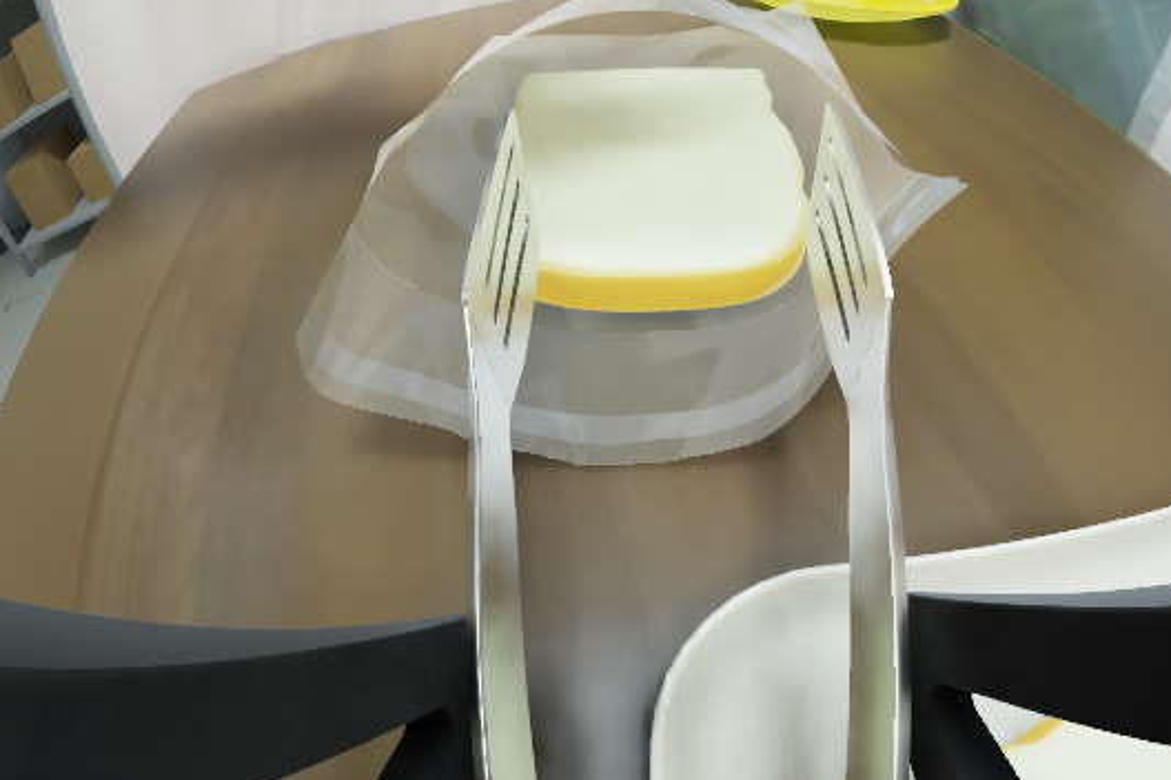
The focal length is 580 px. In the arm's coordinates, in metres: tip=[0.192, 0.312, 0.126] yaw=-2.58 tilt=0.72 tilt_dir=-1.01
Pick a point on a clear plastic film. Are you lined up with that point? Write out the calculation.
Clear plastic film: pixel (726, 415)
Going straight down, the gripper lands at: (682, 688)
Offset right in the image ≈ 0.011 m
Offset up in the image ≈ 0.062 m
Image right, in the arm's axes = (cos(yaw), sin(yaw)) = (cos(-2.58), sin(-2.58)) = (-0.846, -0.533)
Image up, in the arm's axes = (-sin(yaw), cos(yaw)) = (0.533, -0.846)
Move = offset right × image right + offset up × image up = 0.011 × (-0.846, -0.533) + 0.062 × (0.533, -0.846) = (0.024, -0.058) m
New position = tip + move = (0.192, 0.312) + (0.024, -0.058) = (0.216, 0.254) m
Distance to move = √(0.024² + (-0.058)²) = 0.063 m
Lined up (within 0.02 m)? 0.063 ≥ 0.02, so no
